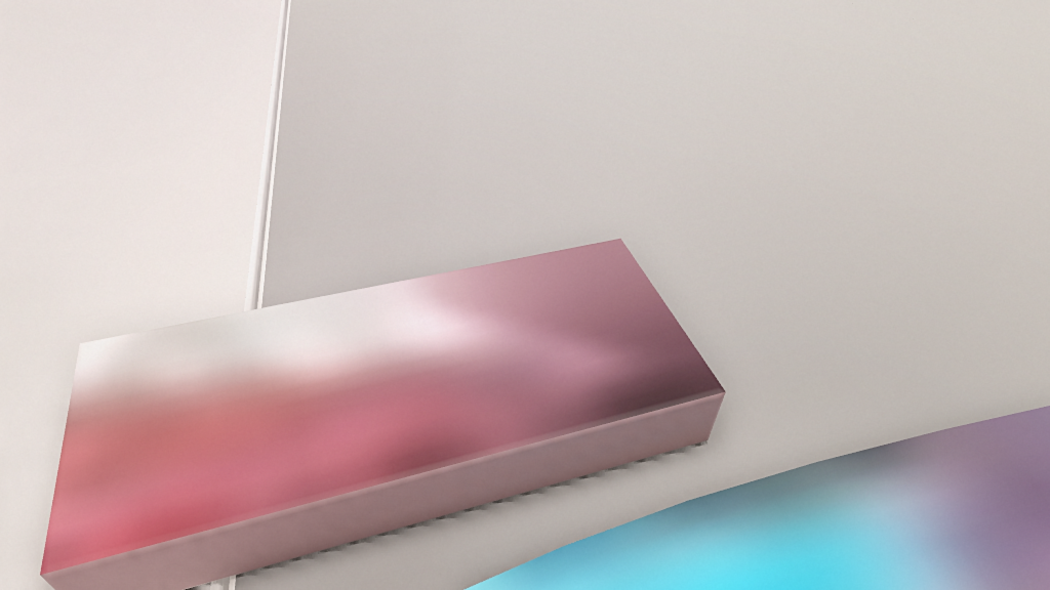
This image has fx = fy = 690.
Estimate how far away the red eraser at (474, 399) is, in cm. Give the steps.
Real span ≈ 9.8 cm
Edge pixels: (56, 481), (701, 355)
Span in the image = √((701 − 56)² + (481 − 355)²) = 657 px
Depth = focal length × real span ÷ span in the image = 690 × 9.8 ÷ 657 = 10.3 cm
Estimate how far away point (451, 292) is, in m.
0.125
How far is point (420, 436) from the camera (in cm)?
10.2
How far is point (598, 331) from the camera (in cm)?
11.9
